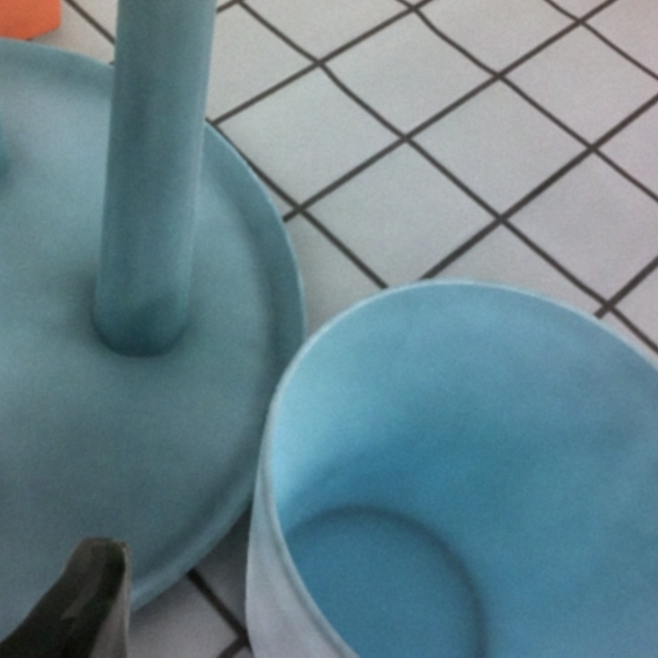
- So if I just push forward from here, do I pass within 5 centimeters of point (340, 367)?
- yes
- How far does the TCP still need to travel forward to reach the level of point (340, 367), in cm?
- Around 5.9 centimeters to go.
- Given the gripper's current pointing direction, how far ahead of the fingertips is point (411, 21), in cm?
- 24.0 centimeters along the approach axis.
- hand lined up w/ point (411, 21) to within 4.6 centimeters?
- no
